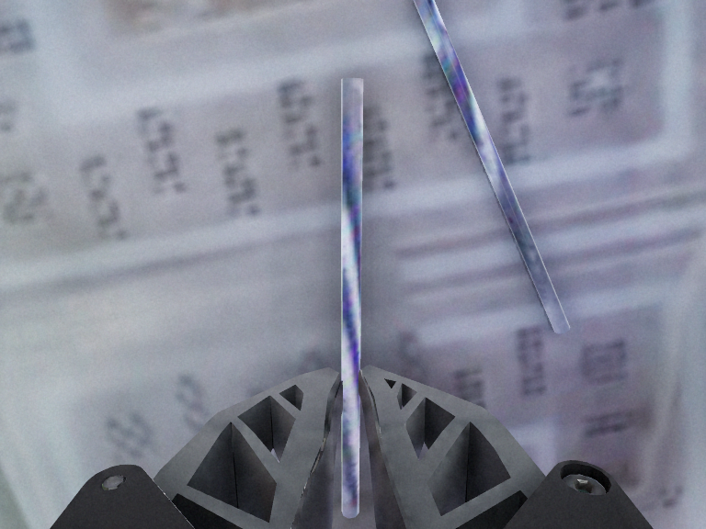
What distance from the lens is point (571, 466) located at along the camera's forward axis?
0.062 m

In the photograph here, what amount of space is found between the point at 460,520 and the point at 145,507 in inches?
1.51

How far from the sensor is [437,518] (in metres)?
0.062

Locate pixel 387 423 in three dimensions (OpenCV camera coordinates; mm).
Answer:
(6, 28, 83)

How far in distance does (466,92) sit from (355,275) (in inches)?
2.37

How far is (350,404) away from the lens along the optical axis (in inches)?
4.76

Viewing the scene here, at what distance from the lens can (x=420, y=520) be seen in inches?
2.43

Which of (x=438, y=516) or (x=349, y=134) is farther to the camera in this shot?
(x=349, y=134)

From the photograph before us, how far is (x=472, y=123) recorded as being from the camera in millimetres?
132

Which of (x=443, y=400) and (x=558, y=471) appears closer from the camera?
(x=558, y=471)

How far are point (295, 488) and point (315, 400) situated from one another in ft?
0.095

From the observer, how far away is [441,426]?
9.2cm

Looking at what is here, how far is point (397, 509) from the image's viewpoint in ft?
0.201

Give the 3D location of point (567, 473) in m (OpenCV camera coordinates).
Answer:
(0.028, 0.027, 0.062)

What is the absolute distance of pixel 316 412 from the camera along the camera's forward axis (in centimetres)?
8.9

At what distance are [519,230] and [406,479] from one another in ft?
0.298

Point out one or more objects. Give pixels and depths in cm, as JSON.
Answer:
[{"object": "rod", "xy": [356, 104], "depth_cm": 10.3}]

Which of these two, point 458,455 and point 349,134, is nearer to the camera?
point 458,455
